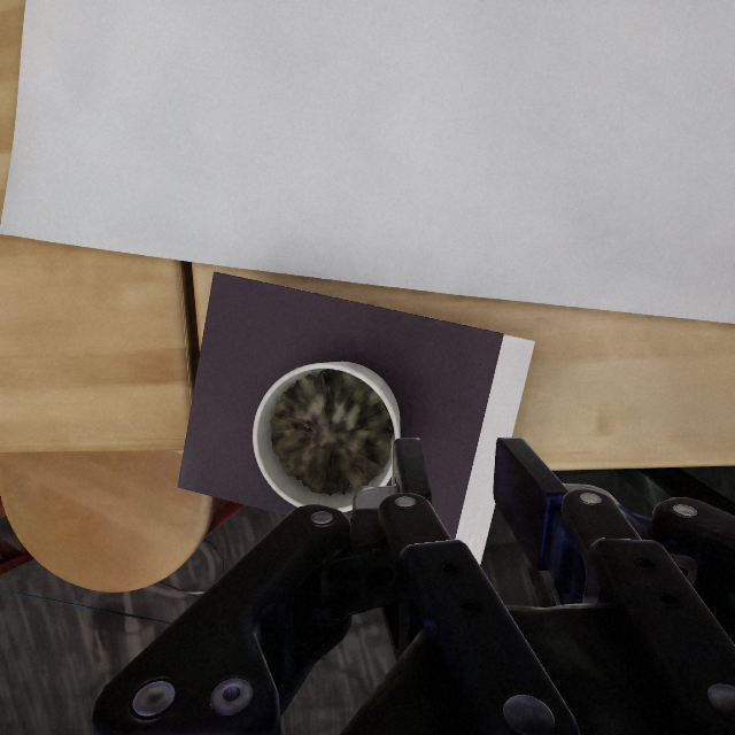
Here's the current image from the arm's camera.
Q: Which of the two, pixel (412, 445) or pixel (391, 106), is further from the camera?
A: pixel (391, 106)
Q: farther from camera: pixel (372, 333) or pixel (118, 35)?
A: pixel (118, 35)
Q: quick q: pixel (335, 317) under 0.2 m from the cam? (Y/N)
A: N
Q: Pixel (546, 705) or pixel (577, 528): which one is farther away from the camera?
A: pixel (577, 528)
